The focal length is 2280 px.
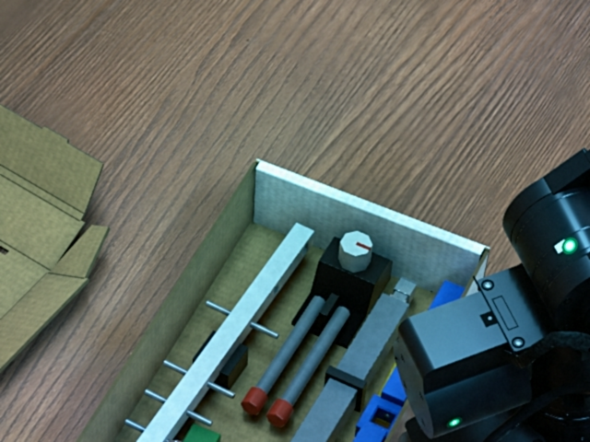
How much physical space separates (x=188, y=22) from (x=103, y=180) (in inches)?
6.60

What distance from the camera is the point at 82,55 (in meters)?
1.685

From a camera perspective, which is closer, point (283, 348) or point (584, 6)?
point (283, 348)

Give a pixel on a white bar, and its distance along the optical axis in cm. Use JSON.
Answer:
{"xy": [207, 366], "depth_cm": 147.0}

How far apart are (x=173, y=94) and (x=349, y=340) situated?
256 millimetres

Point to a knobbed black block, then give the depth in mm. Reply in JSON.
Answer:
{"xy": [367, 274], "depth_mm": 1528}

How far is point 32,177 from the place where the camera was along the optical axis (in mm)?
1575

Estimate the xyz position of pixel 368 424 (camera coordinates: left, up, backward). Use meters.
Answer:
(-0.046, -0.129, -1.447)

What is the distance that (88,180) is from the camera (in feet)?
5.108

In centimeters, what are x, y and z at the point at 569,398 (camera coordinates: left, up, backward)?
(-15.3, -9.9, -127.0)

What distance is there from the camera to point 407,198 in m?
1.613

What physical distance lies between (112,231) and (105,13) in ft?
0.694

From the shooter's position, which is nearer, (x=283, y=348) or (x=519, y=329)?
(x=519, y=329)

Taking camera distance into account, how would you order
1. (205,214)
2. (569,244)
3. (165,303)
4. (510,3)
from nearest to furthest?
(569,244) < (165,303) < (205,214) < (510,3)

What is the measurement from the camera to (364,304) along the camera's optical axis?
1.532m

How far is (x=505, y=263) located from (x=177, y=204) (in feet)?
0.763

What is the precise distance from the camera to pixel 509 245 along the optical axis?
1.590 m

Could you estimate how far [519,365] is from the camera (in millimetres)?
1198

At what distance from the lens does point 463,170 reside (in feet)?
5.355
